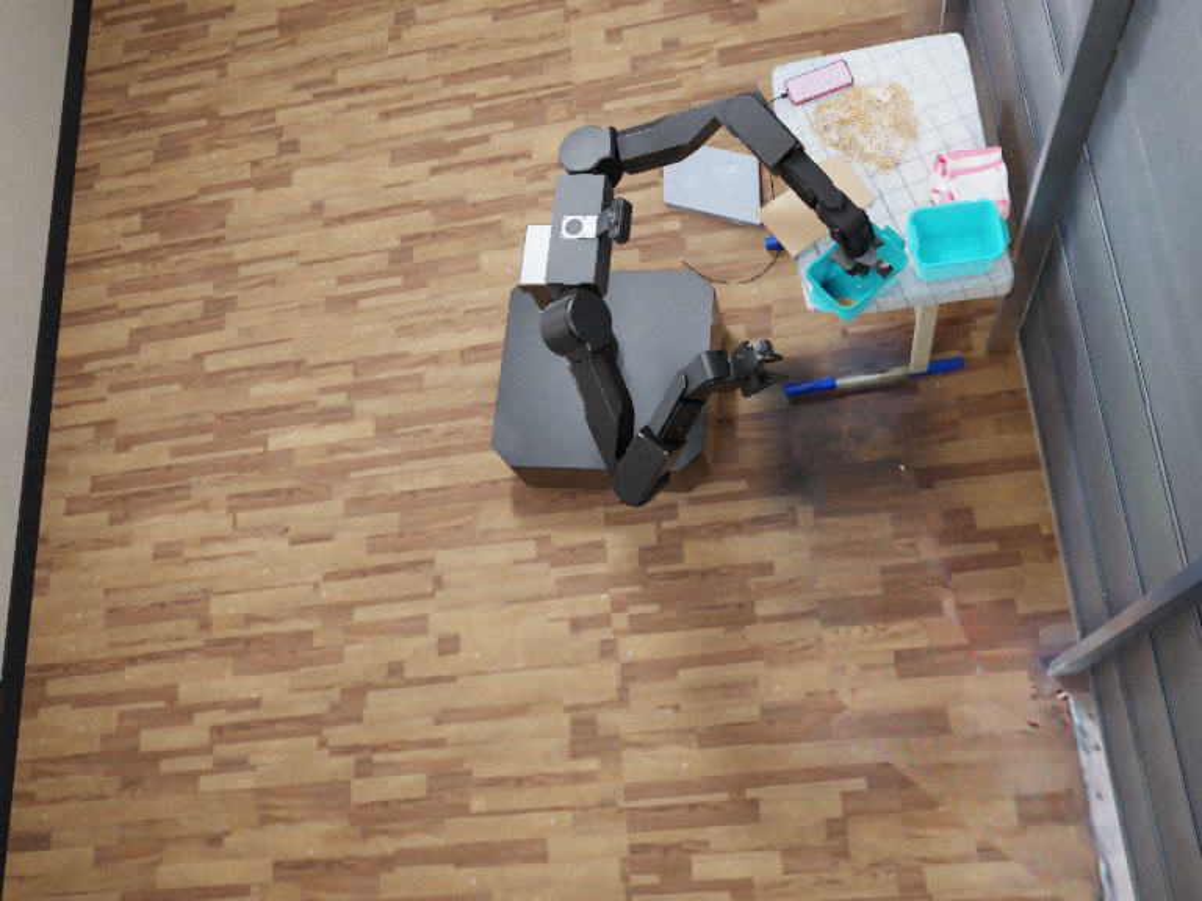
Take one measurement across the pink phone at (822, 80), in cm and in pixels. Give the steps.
Actual size ≈ 15.6 cm
Edges: (787, 94), (849, 71)
Size in pixels = √((849 - 787)² + (94 - 71)²) = 66 px
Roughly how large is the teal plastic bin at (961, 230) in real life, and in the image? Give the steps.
Actual size ≈ 21.7 cm
Edges: (907, 246), (1007, 231)
Size in pixels = √((1007 - 907)² + (246 - 231)²) = 101 px
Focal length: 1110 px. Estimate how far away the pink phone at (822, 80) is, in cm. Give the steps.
Distance from the camera = focal length × actual size / size in pixels = 1110 × 15.6 / 66 = 262.4 cm
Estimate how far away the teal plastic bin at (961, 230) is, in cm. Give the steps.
Distance from the camera = focal length × actual size / size in pixels = 1110 × 21.7 / 101 = 238.5 cm
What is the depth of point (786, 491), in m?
3.18
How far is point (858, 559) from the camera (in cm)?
307.5
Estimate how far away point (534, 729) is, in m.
3.12
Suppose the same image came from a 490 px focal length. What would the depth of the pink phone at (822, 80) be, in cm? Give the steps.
Distance from the camera = focal length × actual size / size in pixels = 490 × 15.6 / 66 = 115.8 cm
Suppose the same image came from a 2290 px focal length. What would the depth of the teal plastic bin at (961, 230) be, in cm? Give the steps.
Distance from the camera = focal length × actual size / size in pixels = 2290 × 21.7 / 101 = 492.0 cm
